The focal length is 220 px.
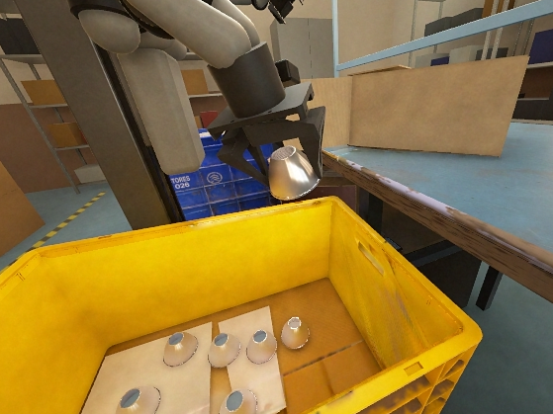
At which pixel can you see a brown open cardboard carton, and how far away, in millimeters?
(437, 96), 389 millimeters

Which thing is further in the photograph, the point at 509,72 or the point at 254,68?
the point at 509,72

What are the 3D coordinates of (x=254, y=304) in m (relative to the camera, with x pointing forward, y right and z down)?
(0.662, -0.045, 0.279)

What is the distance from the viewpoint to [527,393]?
1.927ft

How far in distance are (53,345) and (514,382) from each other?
4.149 ft

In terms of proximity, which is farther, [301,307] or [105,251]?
[301,307]

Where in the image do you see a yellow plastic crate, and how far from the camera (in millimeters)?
(43, 312), 477 millimeters

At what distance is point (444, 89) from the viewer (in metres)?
0.377

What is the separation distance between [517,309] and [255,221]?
1240mm

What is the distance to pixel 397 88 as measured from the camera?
0.434 metres

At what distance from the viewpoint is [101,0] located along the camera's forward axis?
15.86 inches

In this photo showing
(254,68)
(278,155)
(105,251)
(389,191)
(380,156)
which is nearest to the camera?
(254,68)

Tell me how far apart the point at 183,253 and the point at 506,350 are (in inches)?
46.70

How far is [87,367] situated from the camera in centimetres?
55.2

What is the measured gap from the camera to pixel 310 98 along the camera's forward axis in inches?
8.72

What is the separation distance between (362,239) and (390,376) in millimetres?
271

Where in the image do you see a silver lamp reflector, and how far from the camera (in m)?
(295, 164), 0.256 m

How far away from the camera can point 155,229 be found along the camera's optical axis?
20.57 inches

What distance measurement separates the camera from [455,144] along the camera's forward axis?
397 millimetres

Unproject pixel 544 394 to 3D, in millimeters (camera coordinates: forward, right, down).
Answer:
(572, 885, 619)
